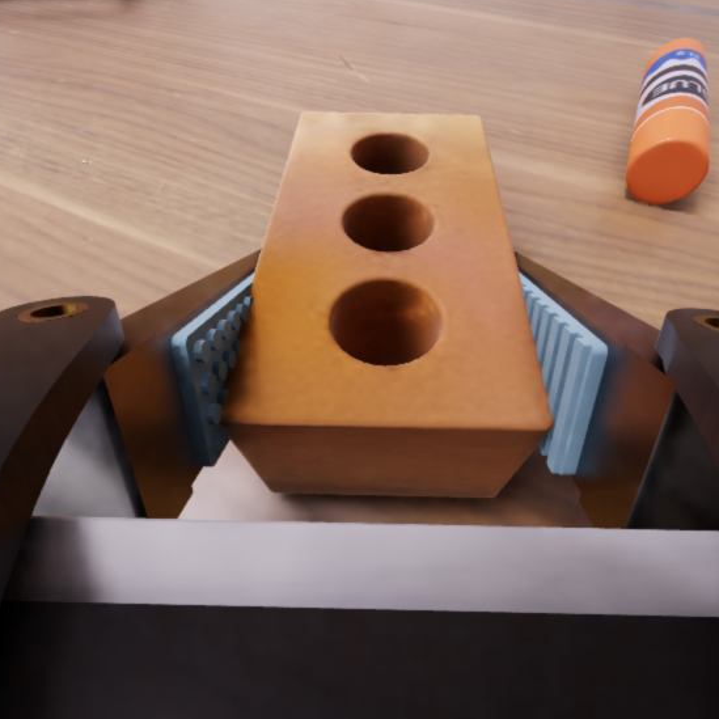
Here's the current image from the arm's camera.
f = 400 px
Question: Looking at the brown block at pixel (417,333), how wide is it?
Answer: ~51 mm

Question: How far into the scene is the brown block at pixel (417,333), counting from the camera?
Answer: ~90 mm

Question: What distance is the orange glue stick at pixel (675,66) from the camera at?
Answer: ~178 mm

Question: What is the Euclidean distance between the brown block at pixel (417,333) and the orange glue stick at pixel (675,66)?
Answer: ~192 mm

